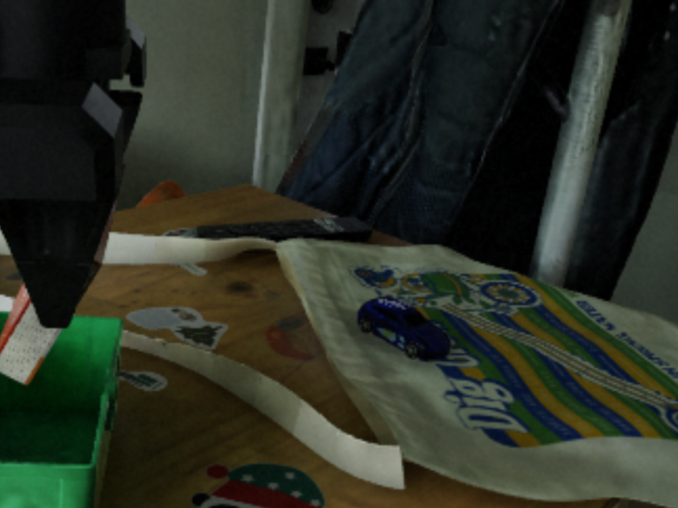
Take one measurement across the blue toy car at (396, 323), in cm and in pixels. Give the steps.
True size ~ 6.9 cm
Edges: (362, 304), (449, 354)
Size in the image = sqrt((449 - 362)**2 + (354 - 304)**2) = 100 px
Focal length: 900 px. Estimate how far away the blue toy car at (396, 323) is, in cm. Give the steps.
Depth = focal length * true size / size in the image = 900 * 6.9 / 100 = 62.1 cm
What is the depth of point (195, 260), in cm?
71.2
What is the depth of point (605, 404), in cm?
56.3
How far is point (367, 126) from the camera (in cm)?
101.6
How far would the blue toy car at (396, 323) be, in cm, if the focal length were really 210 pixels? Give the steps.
Depth = focal length * true size / size in the image = 210 * 6.9 / 100 = 14.5 cm
